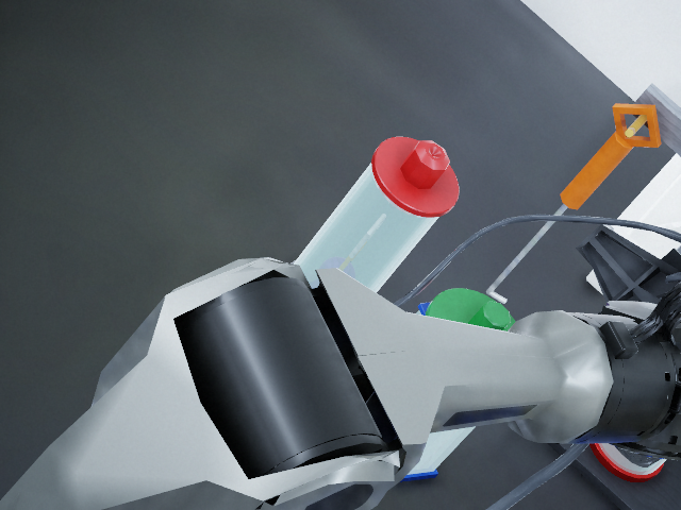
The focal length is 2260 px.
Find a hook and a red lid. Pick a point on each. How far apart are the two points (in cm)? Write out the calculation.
Hook: pixel (578, 185), depth ≈ 134.5 cm
Red lid: pixel (419, 185), depth ≈ 134.9 cm
Offset in the image plane ≈ 9.4 cm
Depth offset = 134.9 - 134.5 = 0.4 cm
Distance = √(offset in the image plane² + depth offset²) = √(9.4² + 0.4²) = 9.4 cm
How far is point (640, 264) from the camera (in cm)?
118.3
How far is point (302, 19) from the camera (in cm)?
162.6
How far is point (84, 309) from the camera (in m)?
1.369
